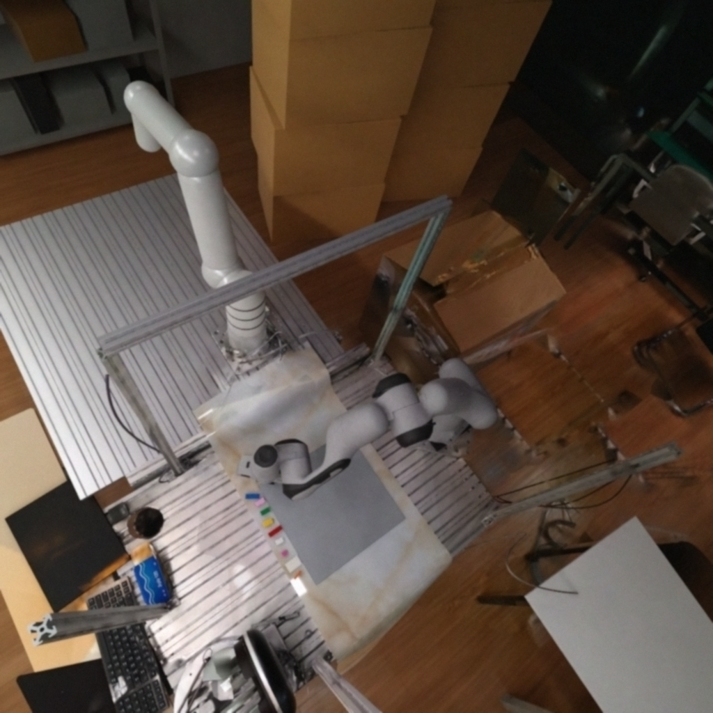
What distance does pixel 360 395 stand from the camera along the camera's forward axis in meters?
1.876

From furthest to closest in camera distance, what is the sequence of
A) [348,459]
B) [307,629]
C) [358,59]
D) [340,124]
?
[340,124] → [358,59] → [307,629] → [348,459]

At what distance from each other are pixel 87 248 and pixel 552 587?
2207 mm

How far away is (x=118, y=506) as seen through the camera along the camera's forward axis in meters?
1.521

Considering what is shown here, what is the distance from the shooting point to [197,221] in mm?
1331

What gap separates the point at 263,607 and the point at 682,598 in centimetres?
154.7

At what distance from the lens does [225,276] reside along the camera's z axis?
1.475 metres

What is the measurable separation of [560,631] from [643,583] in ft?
1.329

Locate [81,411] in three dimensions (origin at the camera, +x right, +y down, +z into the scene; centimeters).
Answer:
(-93.6, 18.6, 158.2)

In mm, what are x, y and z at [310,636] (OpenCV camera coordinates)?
(-145, 878, 1462)

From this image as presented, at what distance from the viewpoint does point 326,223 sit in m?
3.048

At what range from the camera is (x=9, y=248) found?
1.820m

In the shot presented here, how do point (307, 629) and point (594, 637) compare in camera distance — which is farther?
point (594, 637)

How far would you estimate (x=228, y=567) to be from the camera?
1.511 m

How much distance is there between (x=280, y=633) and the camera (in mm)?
1454

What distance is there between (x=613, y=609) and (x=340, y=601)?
100.3 centimetres

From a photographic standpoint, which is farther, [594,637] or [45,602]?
[594,637]

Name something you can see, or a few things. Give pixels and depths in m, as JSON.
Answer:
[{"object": "dark round cylinder", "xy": [143, 521], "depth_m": 1.524}, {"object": "laptop", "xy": [67, 568], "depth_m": 1.419}]
